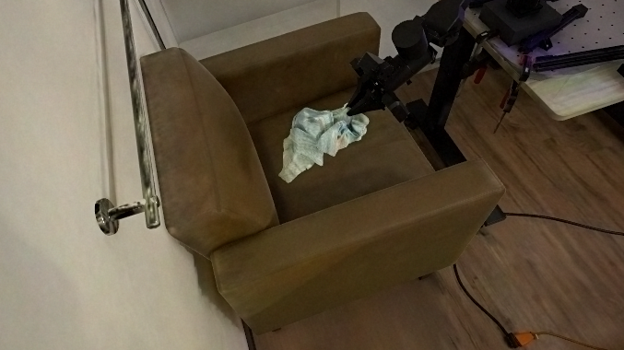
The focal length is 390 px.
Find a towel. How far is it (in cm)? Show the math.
Pixel: (312, 130)
Edges: (299, 111), (328, 153)
Size in the image = sqrt((328 - 299)^2 + (153 - 111)^2) = 51 px
Actual size ≈ 10.7 cm
Depth = focal length * actual size / size in the image = 390 * 10.7 / 51 = 81.8 cm
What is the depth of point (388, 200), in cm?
91.6
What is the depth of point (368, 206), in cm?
91.4
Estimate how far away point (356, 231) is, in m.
0.885
